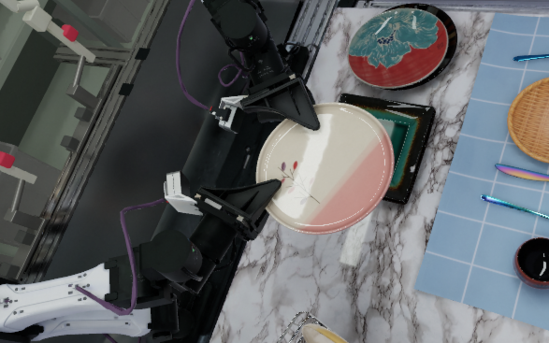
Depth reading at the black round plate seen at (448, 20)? 103.2 cm.
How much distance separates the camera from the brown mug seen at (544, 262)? 80.1 cm.
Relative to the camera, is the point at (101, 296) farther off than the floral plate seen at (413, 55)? No.
